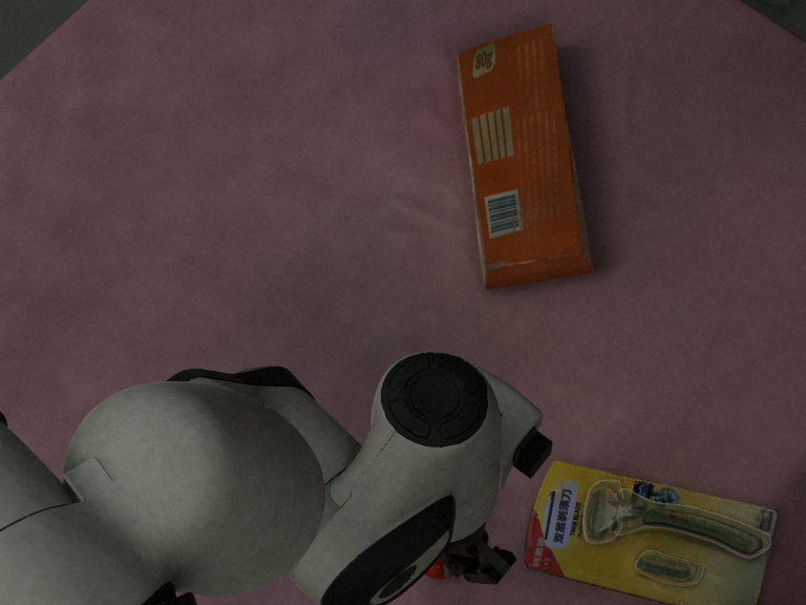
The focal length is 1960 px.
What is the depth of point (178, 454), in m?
0.942
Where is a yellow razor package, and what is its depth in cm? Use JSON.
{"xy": [718, 545], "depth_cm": 157.2}
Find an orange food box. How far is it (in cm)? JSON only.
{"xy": [543, 225], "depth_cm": 162.9}
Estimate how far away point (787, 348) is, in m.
1.626
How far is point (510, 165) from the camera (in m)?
1.651
